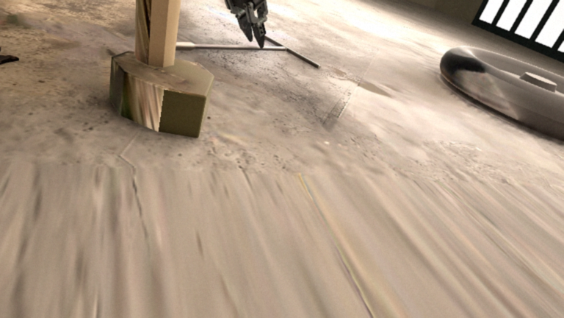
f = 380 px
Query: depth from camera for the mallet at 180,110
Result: approximately 403 millimeters
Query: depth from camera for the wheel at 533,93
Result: approximately 829 millimeters
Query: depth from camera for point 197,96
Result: approximately 397 millimeters
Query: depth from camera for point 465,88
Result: approximately 928 millimeters
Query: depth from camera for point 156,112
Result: approximately 402 millimeters
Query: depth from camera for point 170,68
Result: approximately 435 millimeters
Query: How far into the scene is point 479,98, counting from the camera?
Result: approximately 901 millimeters
